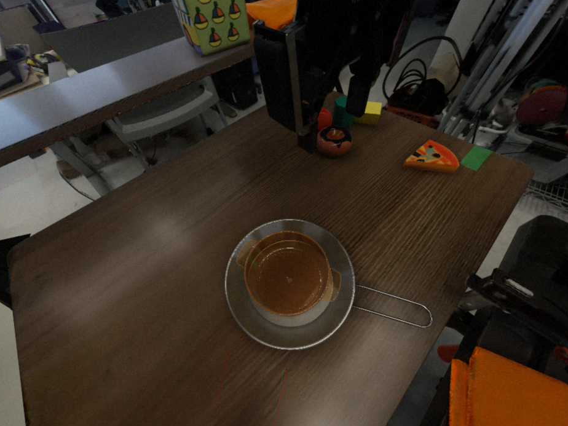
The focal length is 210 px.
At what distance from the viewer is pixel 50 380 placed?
196 millimetres

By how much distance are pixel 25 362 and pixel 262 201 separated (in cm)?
30.5

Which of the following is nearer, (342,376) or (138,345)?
(342,376)

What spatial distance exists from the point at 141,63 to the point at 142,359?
0.389 metres

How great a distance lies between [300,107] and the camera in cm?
14.7

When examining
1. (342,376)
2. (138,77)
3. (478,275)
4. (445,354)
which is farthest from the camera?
(478,275)

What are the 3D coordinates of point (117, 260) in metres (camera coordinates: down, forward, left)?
(0.062, 0.264, 0.219)

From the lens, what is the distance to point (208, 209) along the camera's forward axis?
30.1 centimetres

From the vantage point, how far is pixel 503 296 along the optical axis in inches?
7.22

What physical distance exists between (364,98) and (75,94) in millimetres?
353

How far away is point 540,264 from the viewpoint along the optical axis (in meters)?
0.228

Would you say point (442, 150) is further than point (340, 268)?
Yes

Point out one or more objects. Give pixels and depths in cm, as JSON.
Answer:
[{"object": "amber transparent pot", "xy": [291, 264], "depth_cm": 24.0}, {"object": "brown donut", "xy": [331, 136], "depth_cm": 34.5}, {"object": "toy pizza slice", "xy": [436, 161], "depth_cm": 30.6}]

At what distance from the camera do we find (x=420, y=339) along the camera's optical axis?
0.656 feet

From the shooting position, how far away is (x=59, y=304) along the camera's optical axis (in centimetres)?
23.6

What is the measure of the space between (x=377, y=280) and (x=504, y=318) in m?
0.114

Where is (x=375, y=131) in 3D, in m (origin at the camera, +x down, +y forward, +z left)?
(-0.149, 0.379, -0.166)

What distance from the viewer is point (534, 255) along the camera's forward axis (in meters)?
0.233
